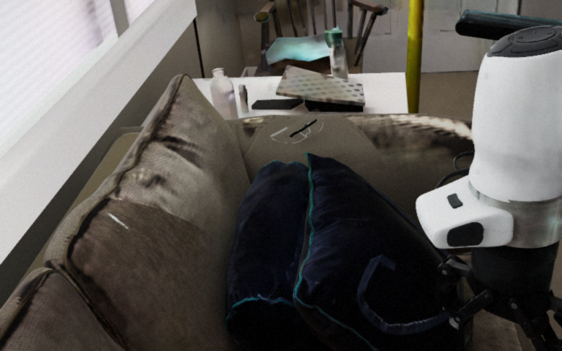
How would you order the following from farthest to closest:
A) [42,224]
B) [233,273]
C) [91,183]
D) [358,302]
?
[42,224] > [91,183] > [233,273] > [358,302]

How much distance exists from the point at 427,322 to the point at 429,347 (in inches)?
1.71

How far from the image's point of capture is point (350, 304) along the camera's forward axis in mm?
1026

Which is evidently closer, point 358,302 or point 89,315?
point 89,315

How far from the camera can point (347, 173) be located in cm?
126.3

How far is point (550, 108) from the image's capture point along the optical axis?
0.494 meters

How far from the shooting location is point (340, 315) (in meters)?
1.020

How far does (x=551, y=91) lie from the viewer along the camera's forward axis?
489 millimetres

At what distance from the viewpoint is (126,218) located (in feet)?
3.475

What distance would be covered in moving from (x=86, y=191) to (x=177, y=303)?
0.447m

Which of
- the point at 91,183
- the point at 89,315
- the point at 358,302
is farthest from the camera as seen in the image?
the point at 91,183

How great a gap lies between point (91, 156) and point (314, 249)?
3.100 feet

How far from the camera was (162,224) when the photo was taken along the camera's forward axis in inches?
43.22

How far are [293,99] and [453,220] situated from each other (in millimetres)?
1479

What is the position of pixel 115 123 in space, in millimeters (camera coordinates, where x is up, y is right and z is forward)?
(157, -505, 1964)

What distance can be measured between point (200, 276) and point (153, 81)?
131.9cm

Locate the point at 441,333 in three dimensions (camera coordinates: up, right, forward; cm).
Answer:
(-27.4, 27.8, 111.4)

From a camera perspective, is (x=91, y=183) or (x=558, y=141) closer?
(x=558, y=141)

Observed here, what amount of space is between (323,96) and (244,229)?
0.769 meters

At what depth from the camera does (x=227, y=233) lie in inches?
48.97

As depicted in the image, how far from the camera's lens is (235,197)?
4.432ft

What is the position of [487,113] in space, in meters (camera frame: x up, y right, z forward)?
(0.050, 0.167, 0.520)

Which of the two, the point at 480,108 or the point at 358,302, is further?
the point at 358,302
